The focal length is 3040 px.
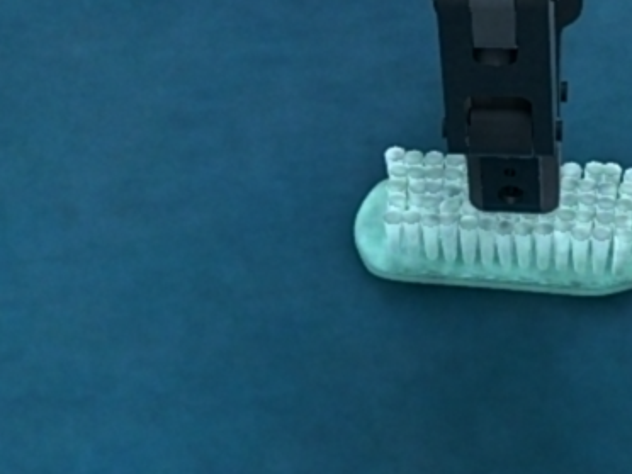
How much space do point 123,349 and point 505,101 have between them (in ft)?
0.443

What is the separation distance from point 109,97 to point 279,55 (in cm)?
4.9

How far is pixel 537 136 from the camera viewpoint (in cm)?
67.7

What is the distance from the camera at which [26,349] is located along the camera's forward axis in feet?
2.516

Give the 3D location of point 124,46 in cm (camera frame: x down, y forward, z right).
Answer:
(-5.3, 84.6, -5.3)

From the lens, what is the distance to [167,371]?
0.760 meters

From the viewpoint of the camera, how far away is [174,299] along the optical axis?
777 millimetres

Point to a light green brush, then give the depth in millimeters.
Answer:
(573,253), 768 millimeters

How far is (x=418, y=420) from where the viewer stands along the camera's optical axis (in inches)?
29.37

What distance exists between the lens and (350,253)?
787 millimetres

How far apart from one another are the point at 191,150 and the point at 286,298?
6.1 centimetres

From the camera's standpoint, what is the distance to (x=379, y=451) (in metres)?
0.739

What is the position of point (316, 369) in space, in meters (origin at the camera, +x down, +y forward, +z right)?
(0.033, 0.759, 0.000)

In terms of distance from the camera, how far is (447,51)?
65.7 cm

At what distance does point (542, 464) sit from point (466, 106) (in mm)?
104
